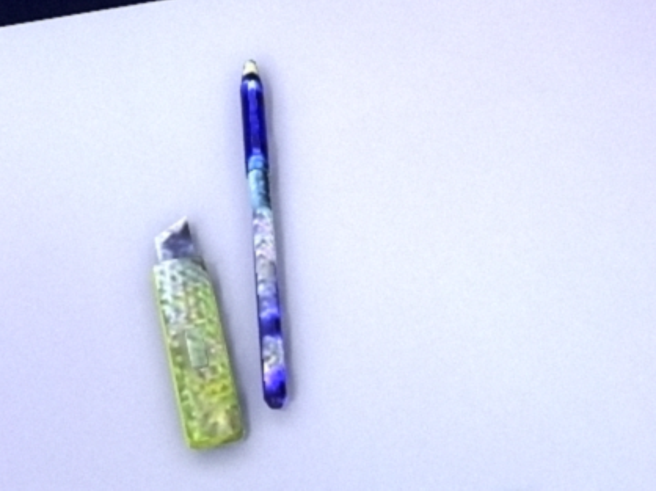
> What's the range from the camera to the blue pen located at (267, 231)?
About 595 mm
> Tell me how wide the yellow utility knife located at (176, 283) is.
About 20 mm
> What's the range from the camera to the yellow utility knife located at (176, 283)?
About 584 mm
